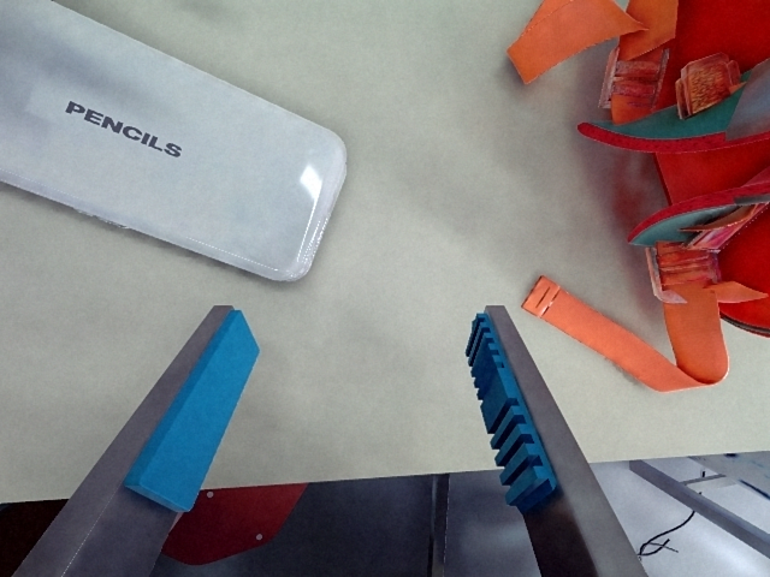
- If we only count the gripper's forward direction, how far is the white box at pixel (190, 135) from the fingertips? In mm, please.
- 90 mm.
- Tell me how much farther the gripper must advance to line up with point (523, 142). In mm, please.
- 151 mm.
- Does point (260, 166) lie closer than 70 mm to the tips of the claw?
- No.
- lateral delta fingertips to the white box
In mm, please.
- 88 mm left.
